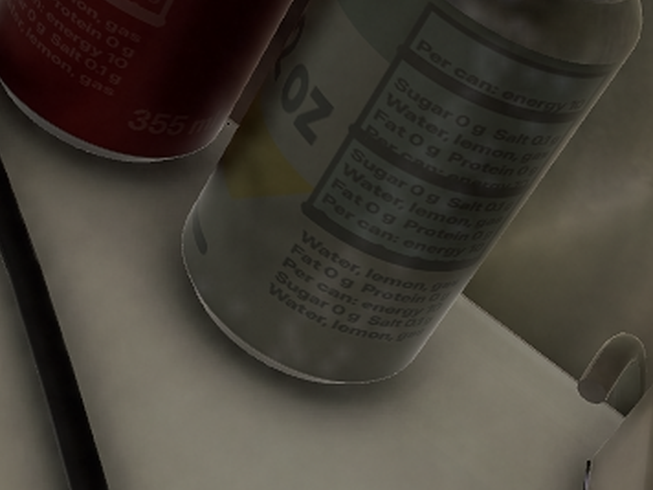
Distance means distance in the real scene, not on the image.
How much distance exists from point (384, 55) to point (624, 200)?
0.115m

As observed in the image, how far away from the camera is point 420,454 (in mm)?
404

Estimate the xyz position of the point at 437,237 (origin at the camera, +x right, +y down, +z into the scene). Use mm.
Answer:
(24, -2, 370)

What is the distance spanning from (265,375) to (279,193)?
0.049 metres

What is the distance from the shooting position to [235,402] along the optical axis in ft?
1.272

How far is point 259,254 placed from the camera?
0.382m

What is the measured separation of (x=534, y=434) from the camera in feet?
1.410

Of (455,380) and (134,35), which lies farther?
(455,380)

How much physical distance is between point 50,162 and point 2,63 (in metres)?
0.027

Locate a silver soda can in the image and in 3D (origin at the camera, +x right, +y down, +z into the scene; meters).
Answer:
[336,189], at (0.002, -0.012, 0.365)

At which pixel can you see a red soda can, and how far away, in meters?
(158, 26), 0.399 meters

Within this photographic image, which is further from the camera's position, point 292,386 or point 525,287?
point 525,287

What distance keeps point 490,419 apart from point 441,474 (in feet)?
0.098

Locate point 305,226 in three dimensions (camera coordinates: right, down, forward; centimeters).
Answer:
(-0.5, -0.4, 37.3)

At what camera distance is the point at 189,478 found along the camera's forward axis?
36.4 cm

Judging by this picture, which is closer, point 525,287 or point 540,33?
point 540,33

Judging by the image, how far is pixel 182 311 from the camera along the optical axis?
40.3 centimetres

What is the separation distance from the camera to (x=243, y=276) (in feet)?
1.268

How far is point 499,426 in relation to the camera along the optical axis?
0.425m
